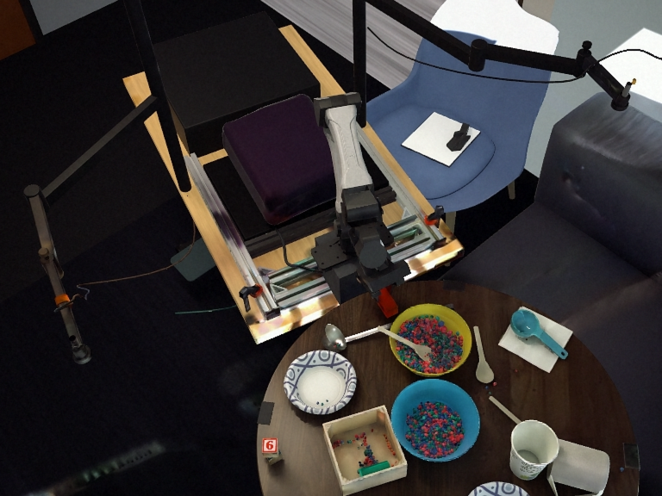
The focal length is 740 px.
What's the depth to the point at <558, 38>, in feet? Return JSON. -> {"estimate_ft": 9.0}
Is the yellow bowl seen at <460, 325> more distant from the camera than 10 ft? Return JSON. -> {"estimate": false}
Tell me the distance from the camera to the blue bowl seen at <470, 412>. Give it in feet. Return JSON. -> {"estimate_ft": 4.9}
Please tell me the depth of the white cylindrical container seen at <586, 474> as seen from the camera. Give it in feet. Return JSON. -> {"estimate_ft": 4.6}
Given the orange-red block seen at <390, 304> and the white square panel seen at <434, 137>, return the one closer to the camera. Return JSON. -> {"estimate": "orange-red block"}
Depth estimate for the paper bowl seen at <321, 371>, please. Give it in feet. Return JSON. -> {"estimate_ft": 5.3}
